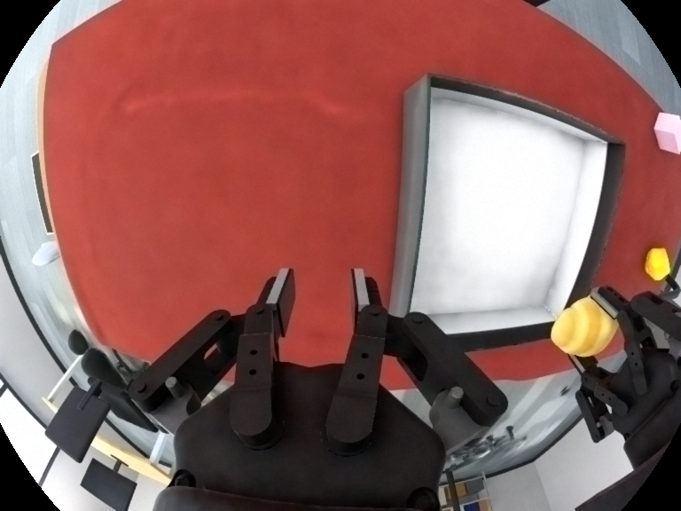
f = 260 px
**Question:** I'd like the distance from the camera to the golden croissant at (587, 333).
**Answer:** About 0.140 meters.

**Question:** How far is the open box at (512, 204) to the golden croissant at (587, 333)?
**Answer:** The distance is about 0.161 meters.

**Question:** depth from camera for the open box at (512, 204)
**Answer:** That's 0.245 meters.

**Question:** Range to the point at (302, 213)?
**Answer:** Roughly 0.258 meters.

**Question:** The point at (150, 29) or the point at (97, 112): which one is farther away from the camera?
**Answer:** It would be the point at (97, 112).

**Question:** Estimate the distance between the camera and the point at (564, 151).
**Answer:** Roughly 0.212 meters.

**Question:** How far back from the lens is the point at (379, 452)?
**Answer:** About 0.056 meters from the camera.

